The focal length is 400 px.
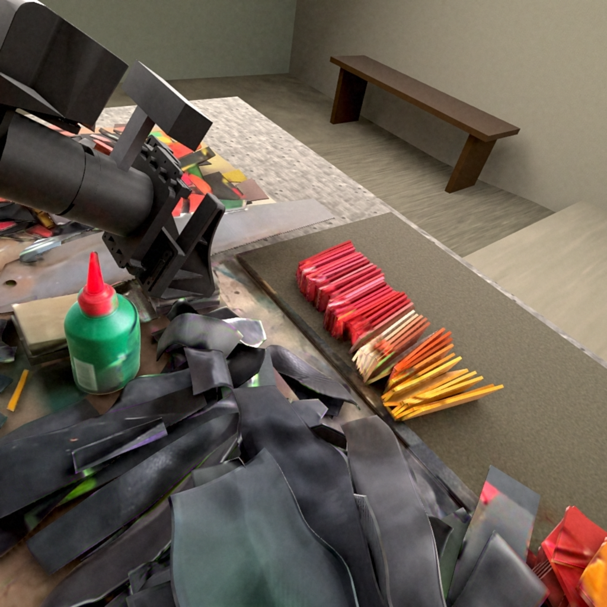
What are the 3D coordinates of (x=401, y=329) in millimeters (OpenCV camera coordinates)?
(111, 30, 451)

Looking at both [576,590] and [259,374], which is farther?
[259,374]

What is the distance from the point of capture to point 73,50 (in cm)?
23.5

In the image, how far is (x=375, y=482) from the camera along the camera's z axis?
0.858ft

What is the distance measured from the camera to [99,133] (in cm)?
67.0

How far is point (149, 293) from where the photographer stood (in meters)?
0.337

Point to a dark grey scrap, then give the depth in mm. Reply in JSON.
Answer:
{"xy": [203, 369], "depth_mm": 340}

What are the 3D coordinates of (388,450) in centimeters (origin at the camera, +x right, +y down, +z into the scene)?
(5.9, 10.2, 27.6)

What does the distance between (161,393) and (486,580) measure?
27.3 cm

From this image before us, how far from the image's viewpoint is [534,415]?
435mm

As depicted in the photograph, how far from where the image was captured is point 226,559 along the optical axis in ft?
0.648

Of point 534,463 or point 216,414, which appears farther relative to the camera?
point 534,463

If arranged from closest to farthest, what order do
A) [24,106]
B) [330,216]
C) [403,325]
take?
[24,106] → [403,325] → [330,216]

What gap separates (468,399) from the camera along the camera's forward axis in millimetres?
410

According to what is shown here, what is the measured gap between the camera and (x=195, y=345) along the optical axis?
0.358 m

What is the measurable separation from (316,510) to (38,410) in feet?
0.773

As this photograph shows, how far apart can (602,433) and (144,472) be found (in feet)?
1.520

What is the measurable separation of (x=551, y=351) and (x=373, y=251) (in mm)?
271
